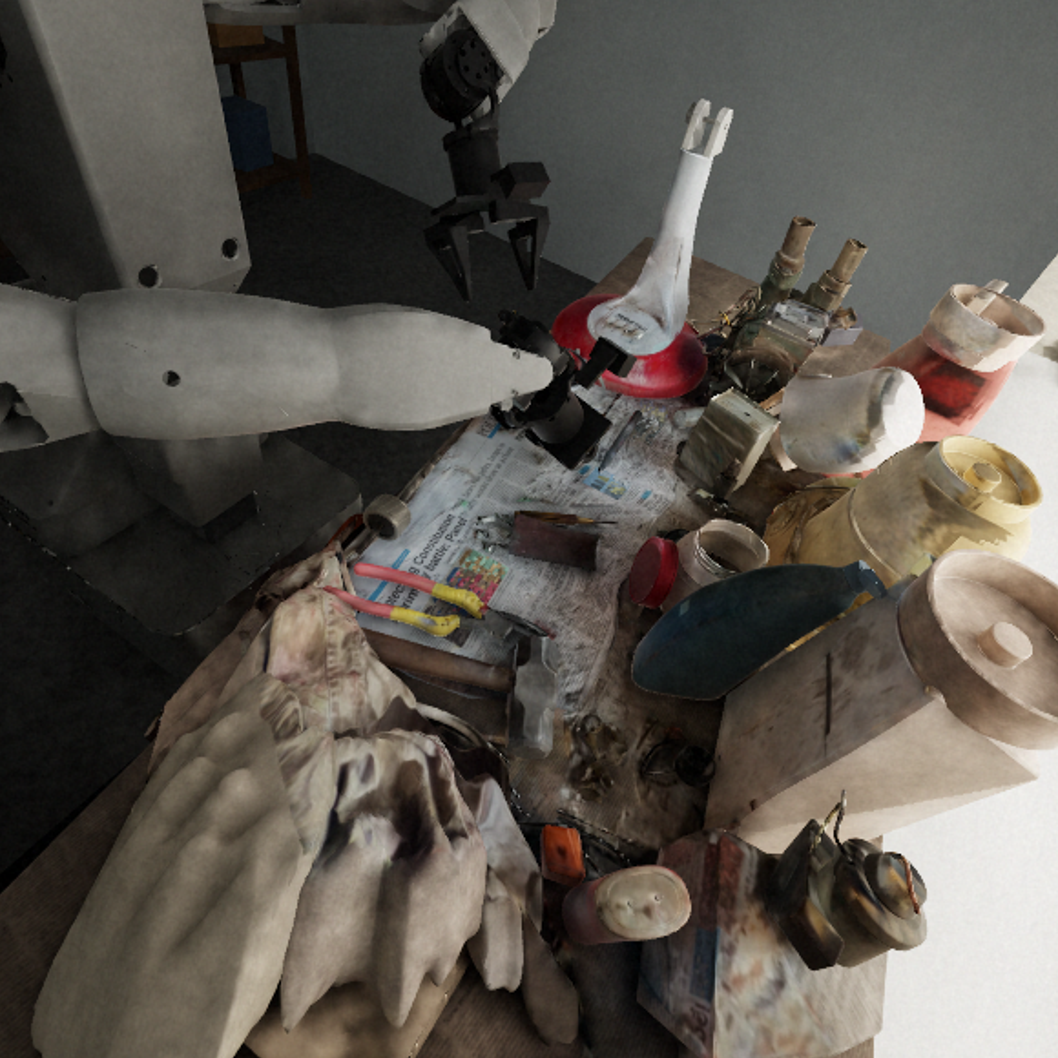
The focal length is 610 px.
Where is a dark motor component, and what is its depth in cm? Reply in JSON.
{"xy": [807, 891], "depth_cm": 38.0}
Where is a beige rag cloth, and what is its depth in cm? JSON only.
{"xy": [270, 934], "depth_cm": 33.4}
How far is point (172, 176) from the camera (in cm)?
70.5
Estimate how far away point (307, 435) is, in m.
1.78
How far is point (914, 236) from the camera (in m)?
2.03
